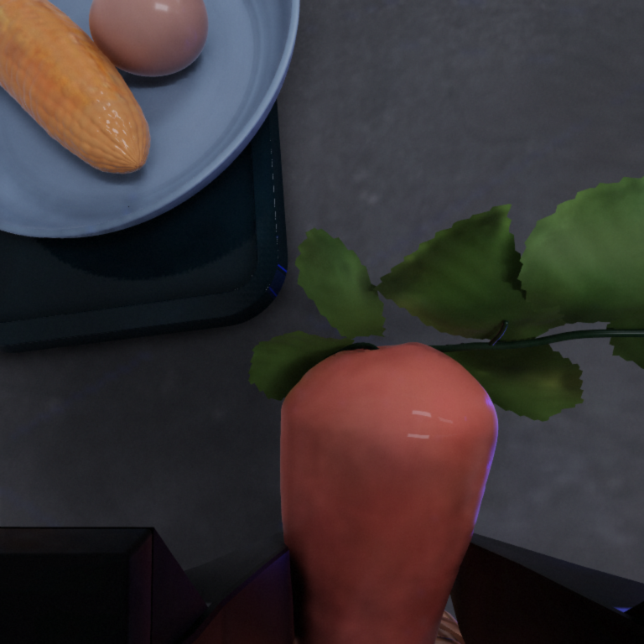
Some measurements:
distance from the red orange vegetable near (417,420) to the orange corn cob near (48,41), in cm? Round it. Just the number.
23
Which is further off, the red orange vegetable near (417,420) or the orange corn cob near (48,41)?
orange corn cob
I'd like to know which is nearer the camera: the spot at pixel (532,331) or the spot at pixel (101,243).
spot at pixel (532,331)
Find the distance between the spot at pixel (326,527) and the camera. Use cm. Round it. Just the number.
8
The spot at pixel (475,64): less than 40 centimetres from camera? Write 1 for yes and 0 for no.
1
Would the spot at pixel (101,264) be more than 17 centimetres from the camera in this shot? Write 1 for yes and 0 for no.
1
does the camera sit more than 42 centimetres from the spot at pixel (189,340)
Write 1 for yes and 0 for no.
0
Camera distance of the spot at pixel (252,178), in cm? Round it. Just the number.
23
